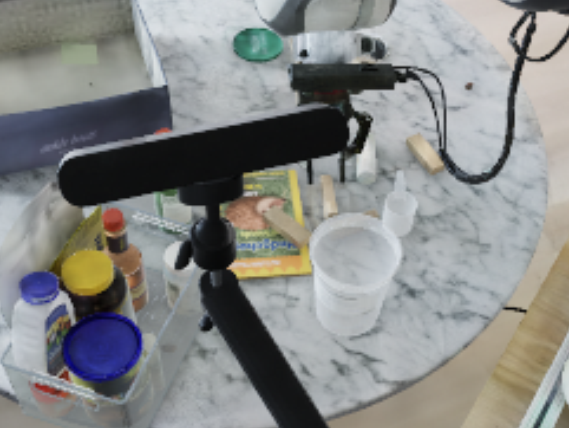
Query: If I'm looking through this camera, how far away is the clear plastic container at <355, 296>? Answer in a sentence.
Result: The clear plastic container at <355, 296> sits about 1080 mm away.
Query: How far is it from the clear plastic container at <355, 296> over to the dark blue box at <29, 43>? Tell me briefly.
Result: Around 747 mm.
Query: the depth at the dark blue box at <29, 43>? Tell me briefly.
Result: About 1498 mm.
